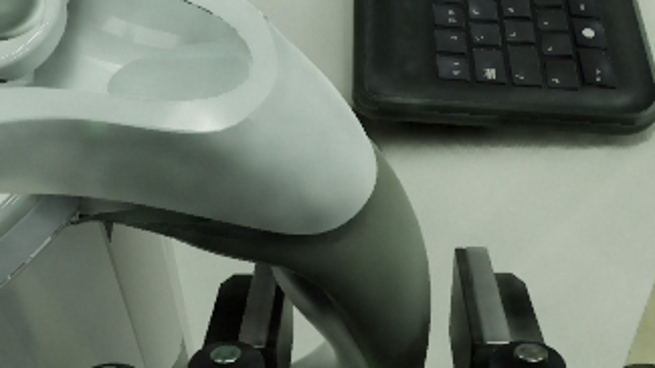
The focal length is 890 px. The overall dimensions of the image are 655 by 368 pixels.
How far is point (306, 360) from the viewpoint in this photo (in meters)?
0.214

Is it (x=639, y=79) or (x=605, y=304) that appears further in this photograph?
(x=639, y=79)

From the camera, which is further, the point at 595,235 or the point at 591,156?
the point at 591,156

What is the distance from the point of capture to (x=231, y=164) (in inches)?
4.95

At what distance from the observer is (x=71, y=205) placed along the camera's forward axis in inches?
5.39

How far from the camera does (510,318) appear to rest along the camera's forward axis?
163mm

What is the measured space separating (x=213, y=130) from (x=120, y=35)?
2.9cm

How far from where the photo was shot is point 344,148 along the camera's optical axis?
0.138 metres

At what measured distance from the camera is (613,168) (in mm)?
433

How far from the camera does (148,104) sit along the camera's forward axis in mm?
123

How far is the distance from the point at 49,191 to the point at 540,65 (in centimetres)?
36.3

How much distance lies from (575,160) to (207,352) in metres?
0.327

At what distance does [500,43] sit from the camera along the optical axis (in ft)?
1.498

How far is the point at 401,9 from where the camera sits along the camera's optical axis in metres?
0.468

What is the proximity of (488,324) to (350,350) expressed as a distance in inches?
1.14

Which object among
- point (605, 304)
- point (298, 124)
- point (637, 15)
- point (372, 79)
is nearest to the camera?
point (298, 124)

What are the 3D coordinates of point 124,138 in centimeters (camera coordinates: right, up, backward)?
(-2.7, 0.6, -12.1)

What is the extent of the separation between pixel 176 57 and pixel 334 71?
0.345 m

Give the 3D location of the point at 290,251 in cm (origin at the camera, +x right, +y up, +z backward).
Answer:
(-0.6, -1.1, -13.9)

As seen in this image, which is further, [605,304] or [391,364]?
[605,304]

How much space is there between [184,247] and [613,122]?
21.6cm

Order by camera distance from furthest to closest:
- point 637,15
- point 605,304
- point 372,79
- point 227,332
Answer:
point 637,15, point 372,79, point 605,304, point 227,332

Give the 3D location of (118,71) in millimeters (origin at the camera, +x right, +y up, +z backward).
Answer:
(-32, 17, -139)
